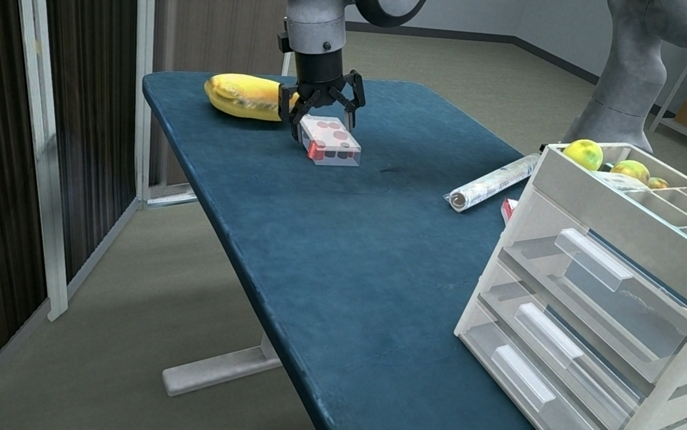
Estimate the camera's range to the yellow lemon-like toy at column 588, row 151.
(1) 62 in (2) 35 in (3) 11 in (4) 19 in
(4)

How far from the camera would you say the white long roll at column 505, row 179 is?
(1) 158 in (2) 77 in (3) 38 in (4) 324 in
(3)

Let me check the distance from the white long roll at column 505, row 179 to the yellow lemon-like toy at column 588, row 151.
(1) 5 in (2) 18 in (3) 37 in (4) 9 in
(2)

What's the as-the-crow-flies distance from the spot at column 336, row 302 to the spot at column 633, row 185?
(1) 23 in (2) 13 in
(2)

I'd like the distance from the camera to the spot at column 30, row 253.
(1) 24 in (2) 50 in
(2)

quick check: the spot at column 633, row 185 or the spot at column 336, row 302 closer to cam?
(1) the spot at column 633, row 185 (2) the spot at column 336, row 302
(1)

What's the camera depth reading for the spot at column 310, row 58?
(1) 33 in (2) 18 in
(1)

